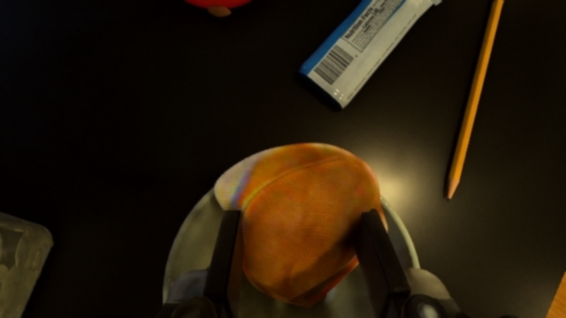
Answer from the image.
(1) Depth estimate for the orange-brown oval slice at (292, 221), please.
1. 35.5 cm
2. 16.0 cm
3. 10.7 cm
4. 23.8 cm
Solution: 3
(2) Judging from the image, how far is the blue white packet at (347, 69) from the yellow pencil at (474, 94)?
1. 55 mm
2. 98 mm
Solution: 2
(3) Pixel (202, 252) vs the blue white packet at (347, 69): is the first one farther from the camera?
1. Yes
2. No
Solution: 2
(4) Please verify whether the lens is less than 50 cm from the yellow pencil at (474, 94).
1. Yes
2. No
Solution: 1
